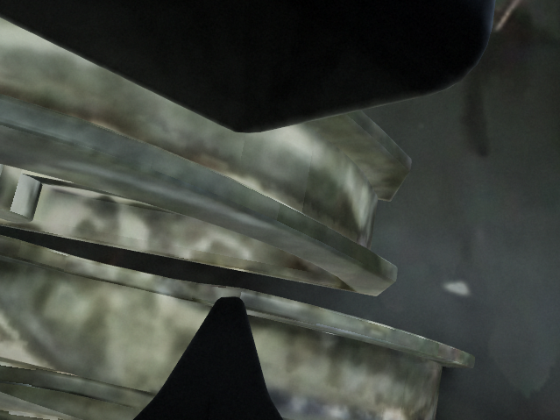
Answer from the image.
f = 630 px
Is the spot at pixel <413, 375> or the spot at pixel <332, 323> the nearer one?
the spot at pixel <332, 323>

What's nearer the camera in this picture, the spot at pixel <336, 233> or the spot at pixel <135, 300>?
Should be the spot at pixel <336, 233>.

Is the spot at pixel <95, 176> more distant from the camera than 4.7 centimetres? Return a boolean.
true

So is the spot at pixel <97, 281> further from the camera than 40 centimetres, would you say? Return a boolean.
false

